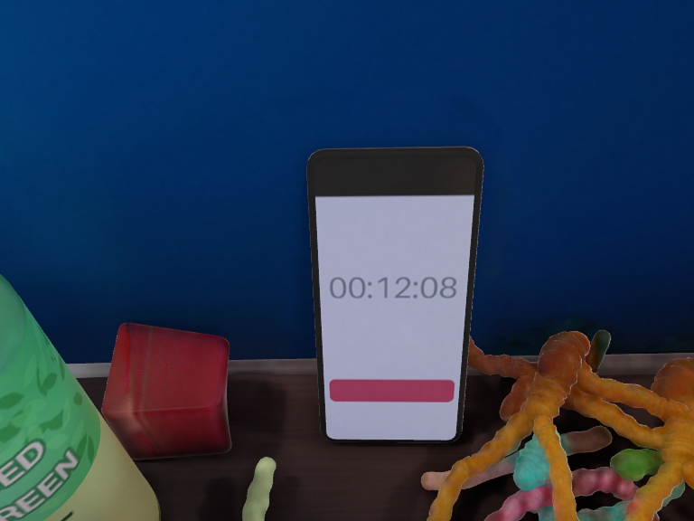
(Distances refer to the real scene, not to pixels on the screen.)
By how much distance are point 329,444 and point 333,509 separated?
3.4cm

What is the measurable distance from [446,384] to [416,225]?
8.6 centimetres

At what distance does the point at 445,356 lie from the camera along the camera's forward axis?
0.881 ft

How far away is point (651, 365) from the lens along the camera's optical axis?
31.8 centimetres

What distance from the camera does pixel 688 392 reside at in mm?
264

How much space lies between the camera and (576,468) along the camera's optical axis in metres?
0.284

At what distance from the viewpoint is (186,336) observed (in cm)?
28.5

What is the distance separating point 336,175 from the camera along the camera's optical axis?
23.3 cm

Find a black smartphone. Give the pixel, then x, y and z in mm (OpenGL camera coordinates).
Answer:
[367, 220], at (9, 17, -241)

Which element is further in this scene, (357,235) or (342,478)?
(342,478)

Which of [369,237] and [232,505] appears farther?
[232,505]

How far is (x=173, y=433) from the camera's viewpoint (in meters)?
0.273

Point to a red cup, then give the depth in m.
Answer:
(177, 383), 0.267 m

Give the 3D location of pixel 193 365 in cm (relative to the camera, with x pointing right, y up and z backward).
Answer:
(-7.5, -5.2, -27.4)

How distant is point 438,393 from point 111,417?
0.156 meters

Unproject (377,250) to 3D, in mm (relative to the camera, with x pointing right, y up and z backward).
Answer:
(13, 5, -246)

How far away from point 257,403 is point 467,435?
118 mm

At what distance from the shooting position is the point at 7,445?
16.4cm

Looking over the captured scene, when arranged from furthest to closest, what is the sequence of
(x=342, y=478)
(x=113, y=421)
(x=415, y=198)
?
1. (x=342, y=478)
2. (x=113, y=421)
3. (x=415, y=198)
